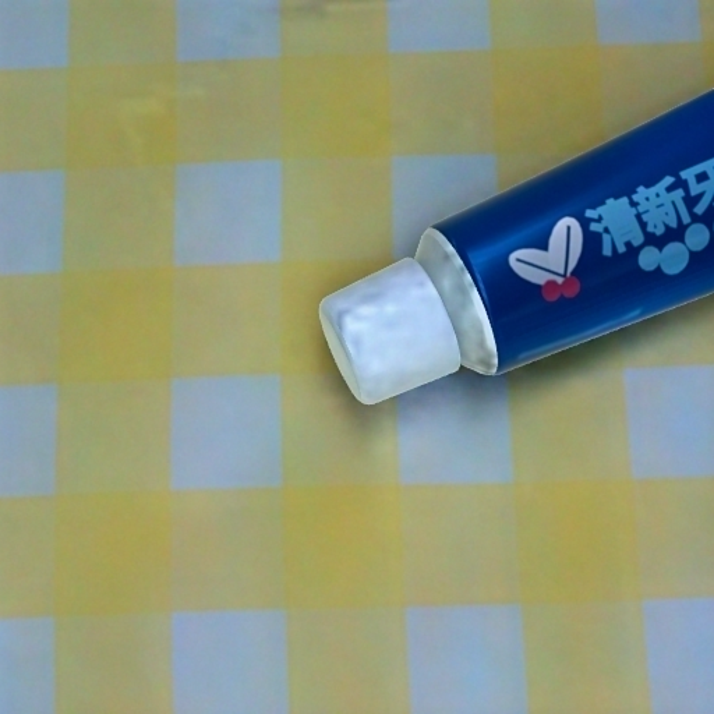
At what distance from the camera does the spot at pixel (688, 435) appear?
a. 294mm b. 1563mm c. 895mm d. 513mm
a.
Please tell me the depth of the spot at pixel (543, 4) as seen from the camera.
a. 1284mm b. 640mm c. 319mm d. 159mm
c.
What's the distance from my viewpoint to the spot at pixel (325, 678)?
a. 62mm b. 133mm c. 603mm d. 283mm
d.
